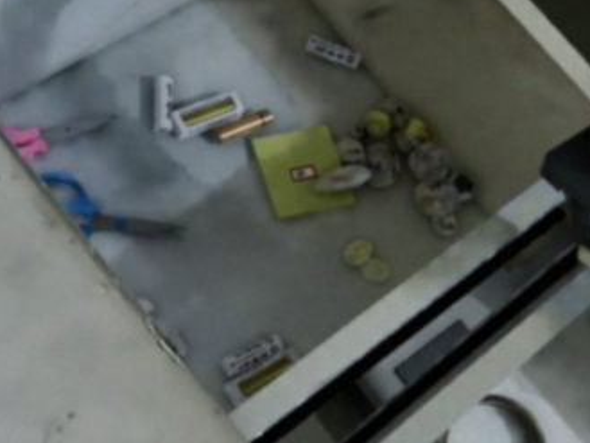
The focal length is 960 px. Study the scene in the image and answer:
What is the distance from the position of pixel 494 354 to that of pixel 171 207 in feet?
0.965

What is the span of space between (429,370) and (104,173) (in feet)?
1.006

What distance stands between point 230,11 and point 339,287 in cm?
27.3

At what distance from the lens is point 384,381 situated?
4.972 feet

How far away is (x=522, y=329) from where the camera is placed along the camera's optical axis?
650mm

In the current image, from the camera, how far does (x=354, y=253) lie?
2.651 ft

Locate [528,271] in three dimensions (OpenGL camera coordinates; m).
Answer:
(0.207, -0.046, -0.873)

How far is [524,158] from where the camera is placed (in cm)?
80.1

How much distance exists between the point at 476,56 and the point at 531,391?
0.275m

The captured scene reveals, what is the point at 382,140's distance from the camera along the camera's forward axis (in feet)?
2.854

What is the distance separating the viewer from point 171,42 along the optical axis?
0.851 meters

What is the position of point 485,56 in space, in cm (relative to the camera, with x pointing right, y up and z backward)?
(14.7, 12.8, -77.8)

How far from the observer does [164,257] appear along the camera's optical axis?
769 millimetres

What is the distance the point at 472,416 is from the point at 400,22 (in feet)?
1.094

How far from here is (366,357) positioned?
26.93 inches

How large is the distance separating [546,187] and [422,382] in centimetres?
16.4

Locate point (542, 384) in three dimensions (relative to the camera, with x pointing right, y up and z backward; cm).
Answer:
(20.4, -13.6, -80.4)

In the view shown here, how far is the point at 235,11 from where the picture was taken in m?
0.882
